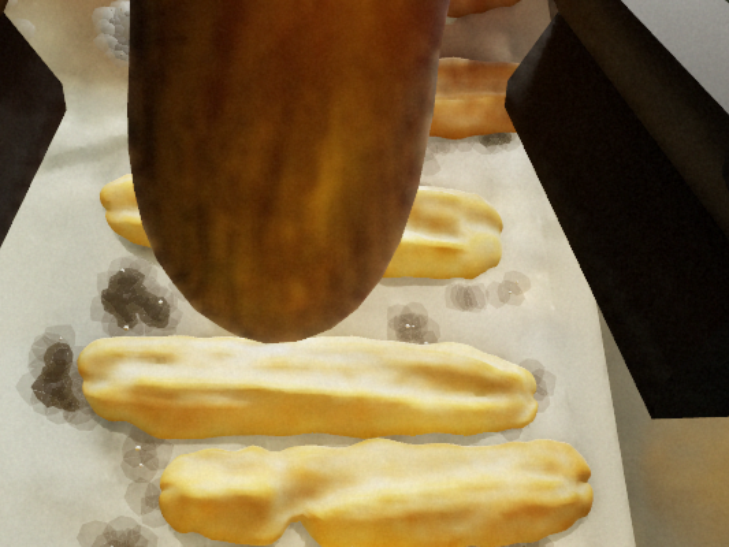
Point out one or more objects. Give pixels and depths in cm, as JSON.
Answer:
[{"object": "dough strip", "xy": [200, 483], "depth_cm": 51.2}]

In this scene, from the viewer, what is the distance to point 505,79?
69.2cm

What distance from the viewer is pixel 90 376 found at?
1.747 ft

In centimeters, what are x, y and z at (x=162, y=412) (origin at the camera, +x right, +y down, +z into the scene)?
(-11.8, 8.1, 52.7)

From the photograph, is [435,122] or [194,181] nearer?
[194,181]

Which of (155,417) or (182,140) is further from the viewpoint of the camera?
(155,417)

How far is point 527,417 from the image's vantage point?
596mm

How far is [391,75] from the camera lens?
0.077 metres

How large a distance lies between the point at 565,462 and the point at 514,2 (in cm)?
37.7

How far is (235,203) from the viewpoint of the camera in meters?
0.078

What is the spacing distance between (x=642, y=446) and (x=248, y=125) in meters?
0.560

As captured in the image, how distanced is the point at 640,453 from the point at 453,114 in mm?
272

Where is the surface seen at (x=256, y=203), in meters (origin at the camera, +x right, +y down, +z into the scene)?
(-0.009, -0.006, 0.078)

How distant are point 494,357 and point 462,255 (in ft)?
0.241

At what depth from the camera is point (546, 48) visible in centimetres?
9.3

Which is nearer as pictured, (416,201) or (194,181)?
(194,181)

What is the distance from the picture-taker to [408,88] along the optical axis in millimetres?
82

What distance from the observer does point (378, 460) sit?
0.552 meters
